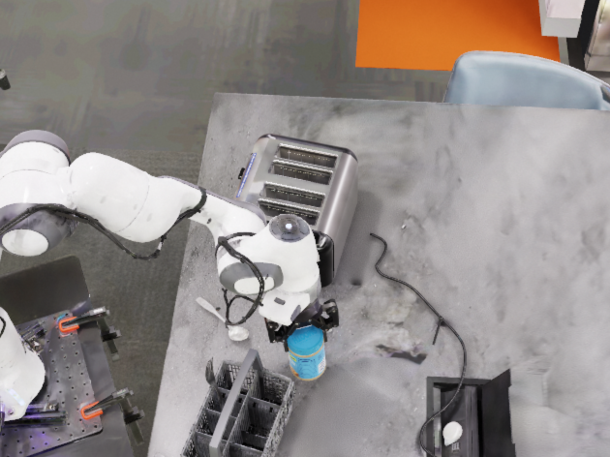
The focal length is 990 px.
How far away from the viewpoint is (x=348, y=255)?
228.3 centimetres

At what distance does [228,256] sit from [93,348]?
1.843 feet

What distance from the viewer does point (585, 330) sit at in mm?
2149

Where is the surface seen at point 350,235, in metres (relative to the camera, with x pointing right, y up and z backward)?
(0.105, -0.017, -2.315)

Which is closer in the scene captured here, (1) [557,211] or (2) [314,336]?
(2) [314,336]

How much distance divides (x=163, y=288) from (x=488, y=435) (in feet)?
5.361

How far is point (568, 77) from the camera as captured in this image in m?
2.696

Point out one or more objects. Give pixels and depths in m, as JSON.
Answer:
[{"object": "grey cutlery basket", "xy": [230, 427], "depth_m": 1.982}, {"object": "blue jar", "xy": [300, 365], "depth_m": 1.982}, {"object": "black outlet lid", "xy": [500, 440], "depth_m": 1.967}]

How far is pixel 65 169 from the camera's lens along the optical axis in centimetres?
157.4

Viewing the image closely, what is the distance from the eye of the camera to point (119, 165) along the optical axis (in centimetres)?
157.8

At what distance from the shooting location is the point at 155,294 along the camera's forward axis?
3371 mm

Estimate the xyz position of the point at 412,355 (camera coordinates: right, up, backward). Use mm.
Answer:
(231, -272, -2127)

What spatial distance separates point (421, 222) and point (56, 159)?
100.1 cm

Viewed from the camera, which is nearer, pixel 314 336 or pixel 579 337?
pixel 314 336

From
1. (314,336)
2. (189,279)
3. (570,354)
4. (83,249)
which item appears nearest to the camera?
(314,336)

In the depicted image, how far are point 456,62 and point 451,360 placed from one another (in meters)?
0.990

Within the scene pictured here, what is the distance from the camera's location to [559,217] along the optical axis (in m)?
2.328

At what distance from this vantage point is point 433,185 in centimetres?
239.4
